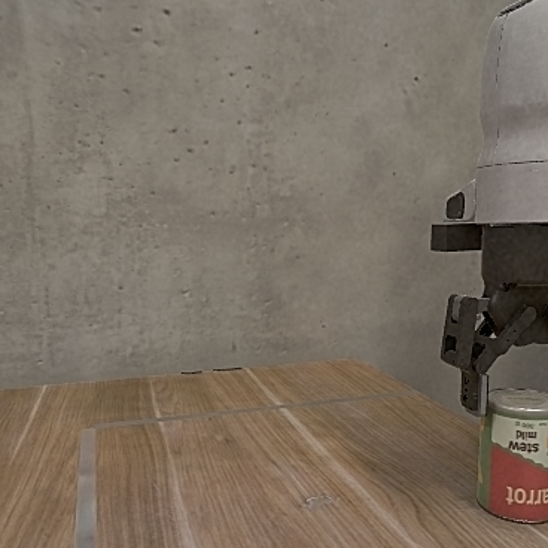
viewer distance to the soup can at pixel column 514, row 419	48.5 centimeters
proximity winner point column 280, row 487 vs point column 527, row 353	point column 280, row 487
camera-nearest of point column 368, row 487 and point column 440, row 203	point column 368, row 487
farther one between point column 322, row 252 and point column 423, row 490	point column 322, row 252
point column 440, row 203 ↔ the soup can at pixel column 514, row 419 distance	67.2 centimeters
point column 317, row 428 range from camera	71.8 centimeters
